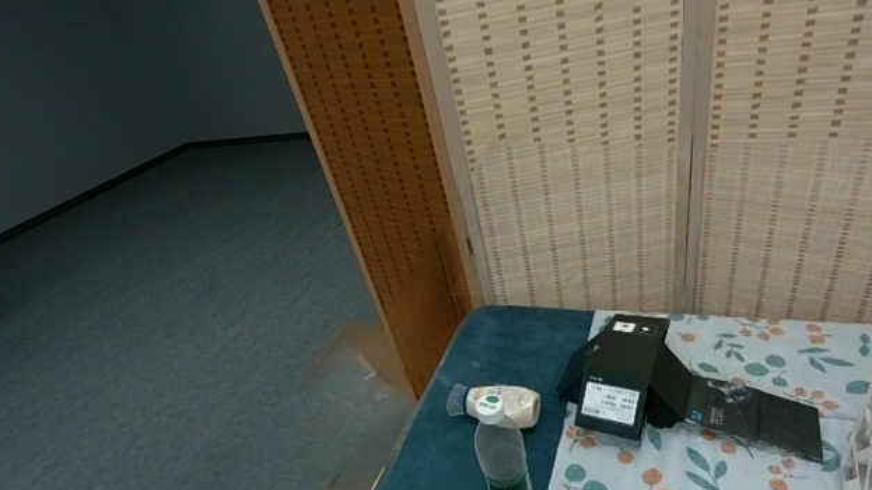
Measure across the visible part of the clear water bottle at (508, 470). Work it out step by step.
Actual size ≈ 5.3 cm
Edge pixels: (485, 477), (526, 465)
Apparent size = √((526 - 485)² + (477 - 465)²) = 43 px
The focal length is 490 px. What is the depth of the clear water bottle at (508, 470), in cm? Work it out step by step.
Depth = focal length × actual size / apparent size = 490 × 5.3 / 43 = 60.4 cm
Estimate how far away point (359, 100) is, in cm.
105.9
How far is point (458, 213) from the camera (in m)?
1.05
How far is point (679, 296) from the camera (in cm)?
121.4
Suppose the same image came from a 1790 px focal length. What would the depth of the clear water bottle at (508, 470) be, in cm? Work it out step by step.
Depth = focal length × actual size / apparent size = 1790 × 5.3 / 43 = 220.6 cm
